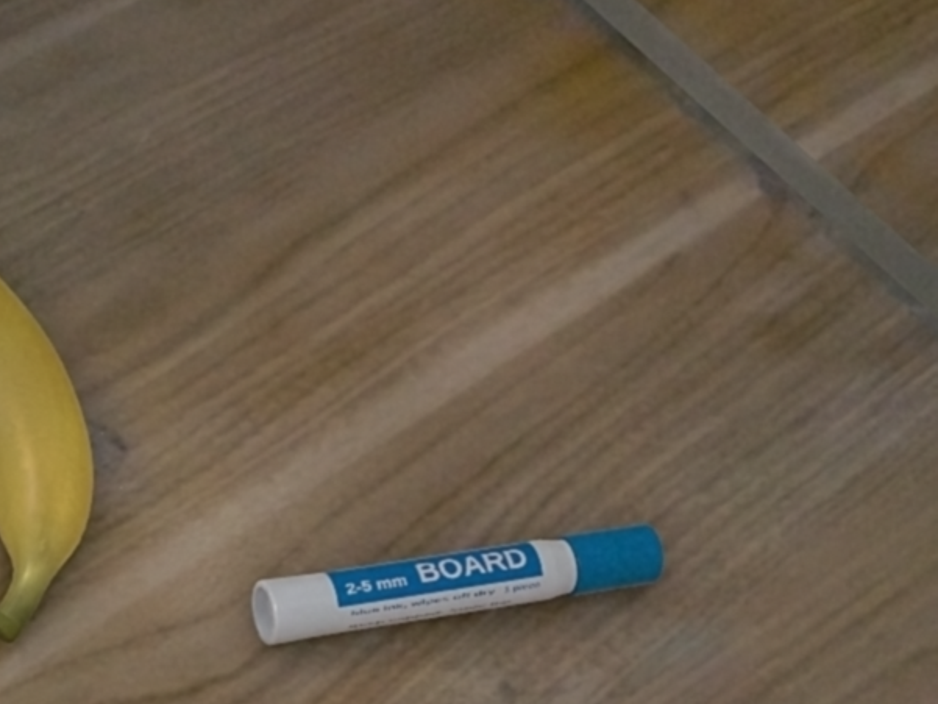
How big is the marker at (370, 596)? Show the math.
Physical size: about 9.4 cm
Opposite edges: (253, 614), (575, 567)
Size in pixels = sqrt((575 - 253)^2 + (614 - 567)^2) = 325 px
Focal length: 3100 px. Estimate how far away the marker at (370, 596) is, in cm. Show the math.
Depth = focal length * physical size / size in pixels = 3100 * 9.4 / 325 = 89.7 cm
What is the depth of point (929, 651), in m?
0.917
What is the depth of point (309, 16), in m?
1.009
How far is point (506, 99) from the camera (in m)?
1.008
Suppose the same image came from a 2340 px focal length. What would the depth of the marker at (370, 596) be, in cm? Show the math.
Depth = focal length * physical size / size in pixels = 2340 * 9.4 / 325 = 67.7 cm
